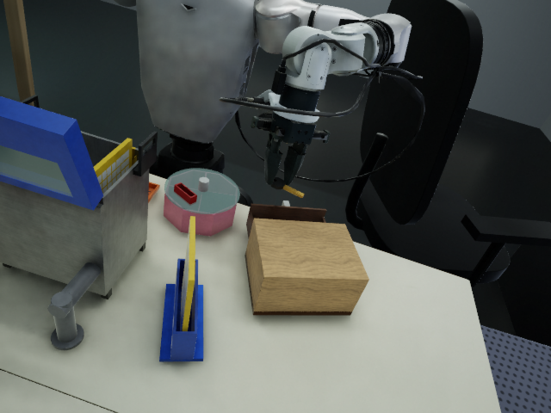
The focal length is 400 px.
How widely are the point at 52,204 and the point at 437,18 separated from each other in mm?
847

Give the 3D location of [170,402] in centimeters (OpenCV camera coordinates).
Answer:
(-11.2, 21.0, 43.0)

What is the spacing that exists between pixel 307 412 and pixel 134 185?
332mm

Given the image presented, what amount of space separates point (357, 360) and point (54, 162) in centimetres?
42.1

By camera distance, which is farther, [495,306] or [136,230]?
[495,306]

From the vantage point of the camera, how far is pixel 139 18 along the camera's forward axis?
684mm

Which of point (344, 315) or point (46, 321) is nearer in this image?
point (46, 321)

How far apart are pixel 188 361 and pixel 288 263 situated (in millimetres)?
169

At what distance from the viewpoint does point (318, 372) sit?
496 mm

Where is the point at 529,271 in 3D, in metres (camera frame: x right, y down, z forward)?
(1.082, 0.278, 1.710)

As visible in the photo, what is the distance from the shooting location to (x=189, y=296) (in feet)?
1.32

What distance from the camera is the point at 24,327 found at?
1.508 ft

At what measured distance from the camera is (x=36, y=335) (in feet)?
1.49

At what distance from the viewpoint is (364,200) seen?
1343 millimetres

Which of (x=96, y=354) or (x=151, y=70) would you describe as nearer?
(x=96, y=354)

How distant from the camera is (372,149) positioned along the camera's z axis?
1.13 m

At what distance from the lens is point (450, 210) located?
1.41 meters
